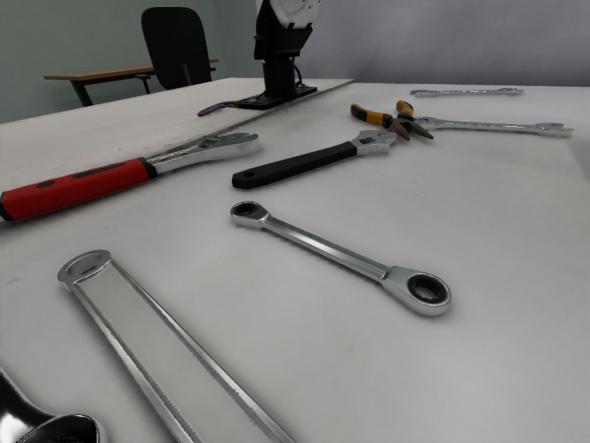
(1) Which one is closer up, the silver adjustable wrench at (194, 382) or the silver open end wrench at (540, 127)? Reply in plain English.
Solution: the silver adjustable wrench
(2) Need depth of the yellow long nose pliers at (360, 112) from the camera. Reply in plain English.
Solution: Close to 35.8 cm.
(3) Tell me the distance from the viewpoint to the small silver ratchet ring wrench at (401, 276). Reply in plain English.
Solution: That's 12.1 cm.
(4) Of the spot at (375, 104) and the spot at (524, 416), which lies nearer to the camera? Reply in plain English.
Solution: The spot at (524, 416), it seems.
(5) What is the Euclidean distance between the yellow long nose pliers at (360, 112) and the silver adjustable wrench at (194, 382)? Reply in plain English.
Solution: Best guess: 36.7 cm.
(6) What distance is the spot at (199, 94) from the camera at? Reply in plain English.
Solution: 63.6 cm or so.
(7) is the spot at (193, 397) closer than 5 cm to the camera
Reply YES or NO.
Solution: NO.
